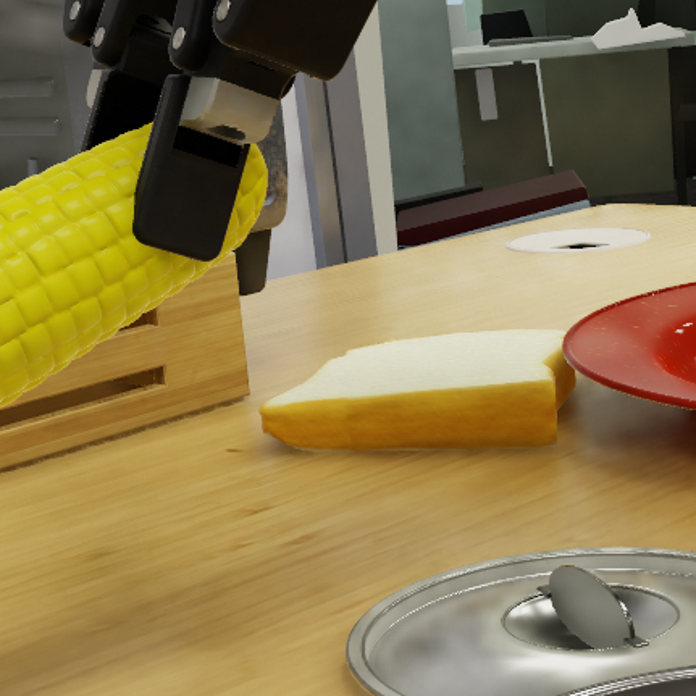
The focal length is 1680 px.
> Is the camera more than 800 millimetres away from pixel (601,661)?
no
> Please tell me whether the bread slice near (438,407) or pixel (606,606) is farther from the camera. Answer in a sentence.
It's the bread slice near (438,407).
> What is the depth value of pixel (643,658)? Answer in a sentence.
The camera is 384 millimetres from pixel (643,658).
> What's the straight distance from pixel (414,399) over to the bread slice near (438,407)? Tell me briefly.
Looks like 9 millimetres.
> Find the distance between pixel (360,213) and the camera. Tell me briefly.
1135 millimetres from the camera.
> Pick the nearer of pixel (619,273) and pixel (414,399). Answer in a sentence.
Pixel (414,399) is in front.
